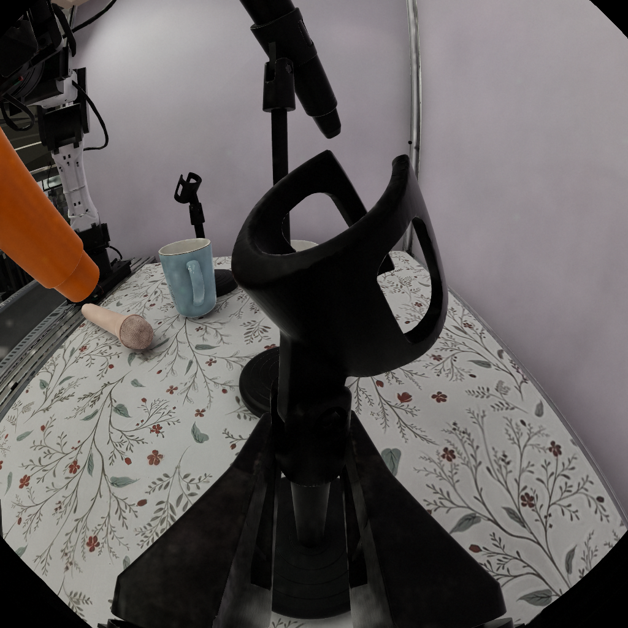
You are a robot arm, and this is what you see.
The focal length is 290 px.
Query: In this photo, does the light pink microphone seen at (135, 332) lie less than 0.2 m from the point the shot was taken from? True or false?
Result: False.
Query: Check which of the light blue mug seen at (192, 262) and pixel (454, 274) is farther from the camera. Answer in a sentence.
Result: It's pixel (454, 274).
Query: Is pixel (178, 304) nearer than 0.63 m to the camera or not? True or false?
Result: True.
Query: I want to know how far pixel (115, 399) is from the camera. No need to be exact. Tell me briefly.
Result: Depth: 0.27 m.
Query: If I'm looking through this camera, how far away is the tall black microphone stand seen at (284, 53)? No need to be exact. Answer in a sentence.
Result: The tall black microphone stand seen at (284, 53) sits about 0.15 m away.
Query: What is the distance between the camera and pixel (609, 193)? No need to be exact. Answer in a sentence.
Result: It's roughly 0.16 m from the lens.
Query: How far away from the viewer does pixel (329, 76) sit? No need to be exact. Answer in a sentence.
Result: I'd estimate 0.54 m.
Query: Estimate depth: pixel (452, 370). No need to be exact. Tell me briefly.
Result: Approximately 0.32 m.
